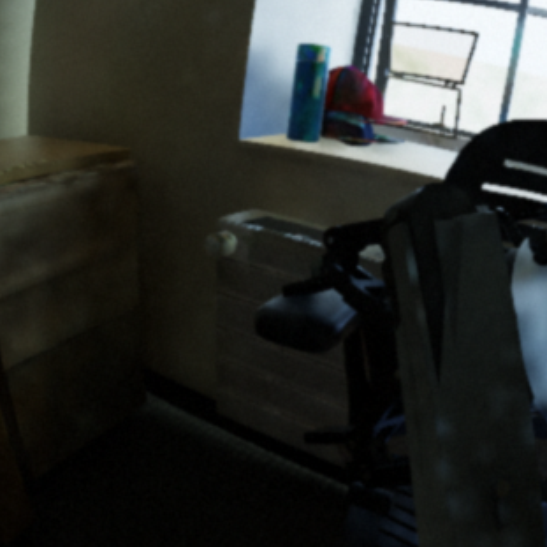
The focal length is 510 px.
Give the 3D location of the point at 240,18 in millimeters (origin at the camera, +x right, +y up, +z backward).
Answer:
(-90, 540, -1003)

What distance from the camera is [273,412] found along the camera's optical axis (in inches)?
39.97

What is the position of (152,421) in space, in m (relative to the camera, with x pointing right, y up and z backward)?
(-0.347, -0.396, -1.359)

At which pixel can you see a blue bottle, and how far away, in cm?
[310, 102], 106.9 cm

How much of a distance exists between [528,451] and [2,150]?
4.131ft

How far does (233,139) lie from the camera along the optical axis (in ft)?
3.579

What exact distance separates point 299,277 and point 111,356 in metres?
0.562

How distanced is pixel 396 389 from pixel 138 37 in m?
1.195

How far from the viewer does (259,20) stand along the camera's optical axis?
1004 mm

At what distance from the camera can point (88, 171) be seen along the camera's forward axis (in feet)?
3.345

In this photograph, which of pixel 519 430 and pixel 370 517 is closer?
pixel 519 430

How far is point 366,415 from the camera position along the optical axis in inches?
10.38

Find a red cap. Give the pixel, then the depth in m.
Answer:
(350,81), 1.071 m

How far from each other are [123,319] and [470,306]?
3.697 ft

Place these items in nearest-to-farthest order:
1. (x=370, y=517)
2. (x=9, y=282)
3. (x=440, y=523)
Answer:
(x=440, y=523), (x=370, y=517), (x=9, y=282)

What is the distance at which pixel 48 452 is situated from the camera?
1.058 m

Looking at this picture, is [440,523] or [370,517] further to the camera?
[370,517]

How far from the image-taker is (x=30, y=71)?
4.722 feet

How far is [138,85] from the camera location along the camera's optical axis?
3.945ft
